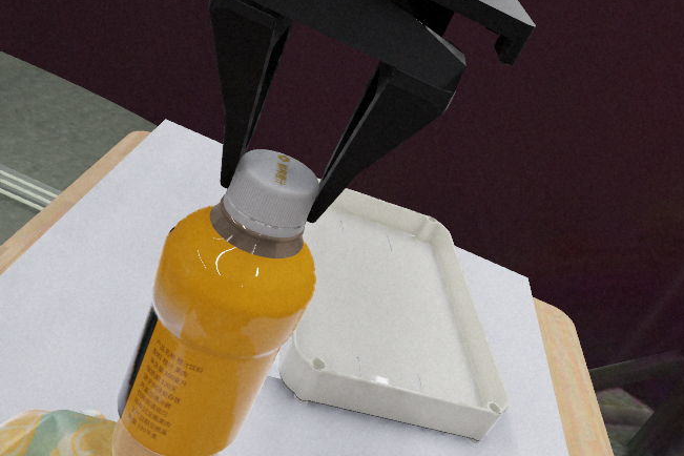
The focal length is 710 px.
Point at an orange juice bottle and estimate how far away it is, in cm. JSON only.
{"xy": [219, 323], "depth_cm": 24.9}
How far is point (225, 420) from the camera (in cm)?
28.1
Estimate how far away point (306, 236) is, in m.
0.754
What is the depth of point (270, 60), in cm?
25.6
